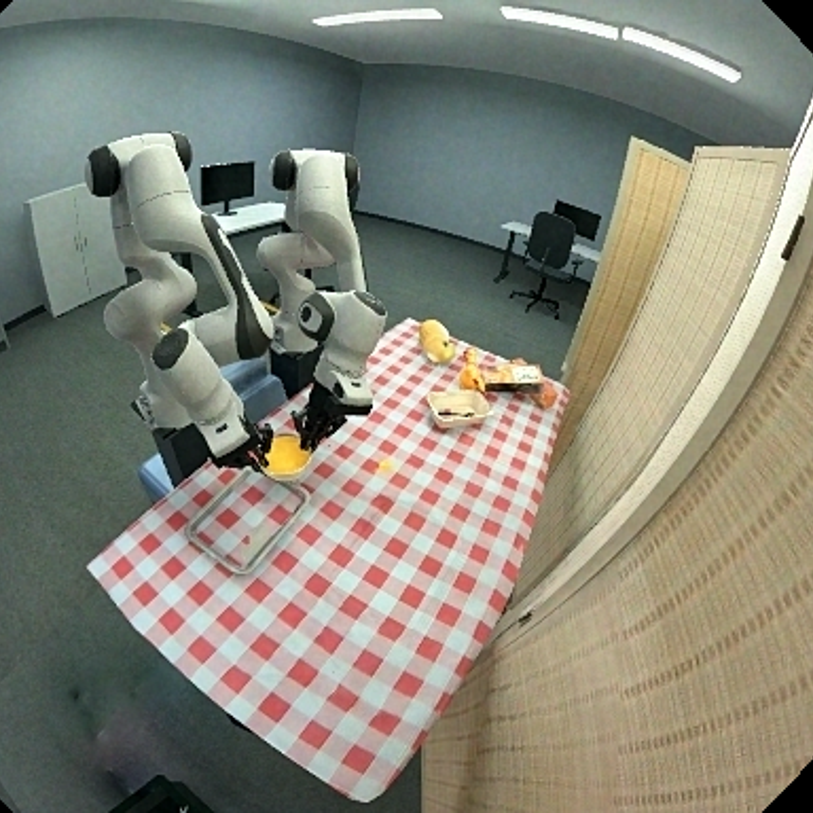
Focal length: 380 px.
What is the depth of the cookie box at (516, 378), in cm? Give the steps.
Physical size ≈ 18.9 cm
Edges: (484, 378), (542, 378)
Size in the image = 542 − 484 = 58 px
Distance from the camera = focal length × physical size / size in the image = 380 × 18.9 / 58 = 123.8 cm
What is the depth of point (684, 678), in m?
0.210
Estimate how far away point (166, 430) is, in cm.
87.8
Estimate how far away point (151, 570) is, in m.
0.599
